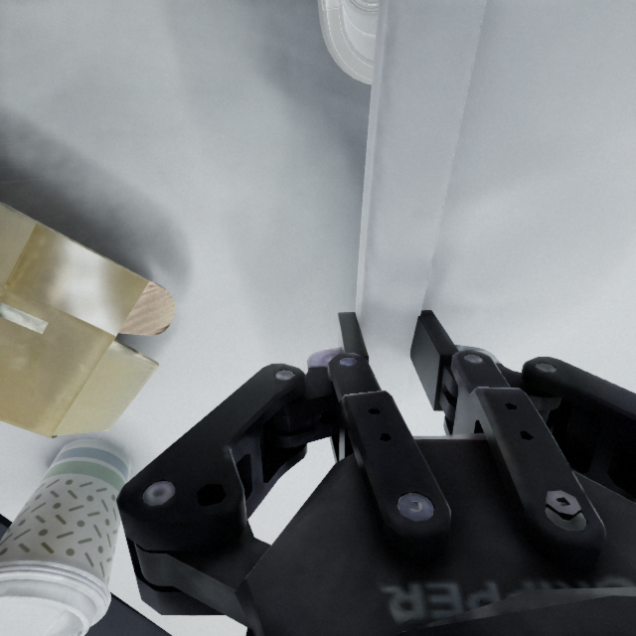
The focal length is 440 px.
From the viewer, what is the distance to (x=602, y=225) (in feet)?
0.485

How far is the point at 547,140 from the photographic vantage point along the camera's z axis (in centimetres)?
12.4

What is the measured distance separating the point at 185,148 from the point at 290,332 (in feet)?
0.469

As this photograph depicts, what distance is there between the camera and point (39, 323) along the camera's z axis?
23.1 centimetres

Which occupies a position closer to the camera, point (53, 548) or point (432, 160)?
point (432, 160)

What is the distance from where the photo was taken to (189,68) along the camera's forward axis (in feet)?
0.754

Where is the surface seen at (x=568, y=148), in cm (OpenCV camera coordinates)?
(7.2, -4.9, 12.6)

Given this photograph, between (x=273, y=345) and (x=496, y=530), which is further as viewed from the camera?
(x=273, y=345)

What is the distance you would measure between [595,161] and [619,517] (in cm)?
10.1

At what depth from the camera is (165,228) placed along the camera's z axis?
276 mm

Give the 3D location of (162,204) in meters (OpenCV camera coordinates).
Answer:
(-0.095, -0.069, 0.268)

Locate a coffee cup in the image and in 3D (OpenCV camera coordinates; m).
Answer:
(62, 523), at (-0.175, 0.140, 0.300)

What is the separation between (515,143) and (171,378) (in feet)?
0.961

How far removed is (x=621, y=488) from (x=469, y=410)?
0.041 m

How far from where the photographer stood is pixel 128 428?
368 millimetres

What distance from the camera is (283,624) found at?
0.207 ft

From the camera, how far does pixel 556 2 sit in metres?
0.100

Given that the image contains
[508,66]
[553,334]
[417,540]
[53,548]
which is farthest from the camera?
[53,548]
